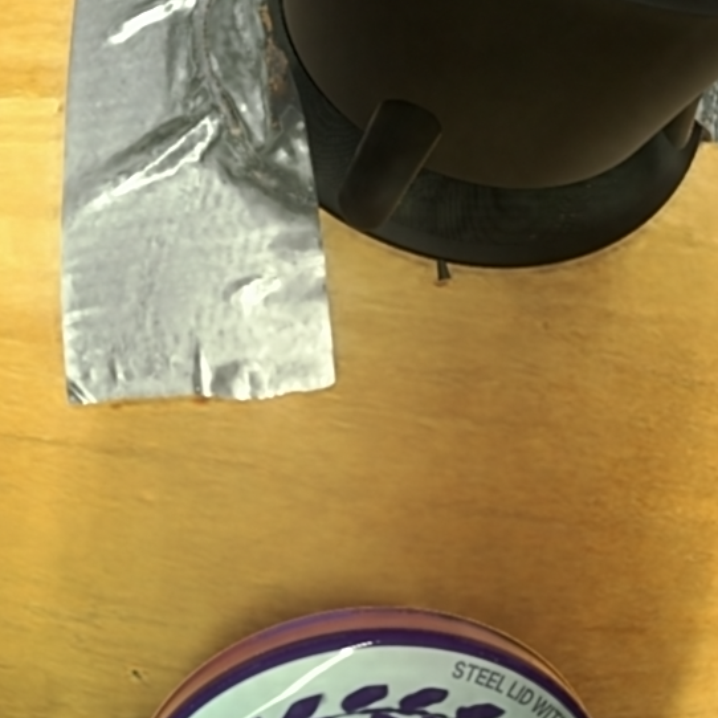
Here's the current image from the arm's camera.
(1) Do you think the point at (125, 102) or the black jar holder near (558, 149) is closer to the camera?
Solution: The black jar holder near (558, 149), it seems.
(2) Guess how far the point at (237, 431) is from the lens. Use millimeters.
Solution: Somewhere near 118 mm.
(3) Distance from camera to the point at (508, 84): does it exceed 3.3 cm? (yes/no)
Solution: Yes.
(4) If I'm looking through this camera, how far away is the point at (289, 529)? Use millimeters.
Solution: Depth: 118 mm.
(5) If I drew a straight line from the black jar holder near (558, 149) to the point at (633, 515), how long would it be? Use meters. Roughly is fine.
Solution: Close to 0.07 m.
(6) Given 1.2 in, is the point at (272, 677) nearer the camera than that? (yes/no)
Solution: No.
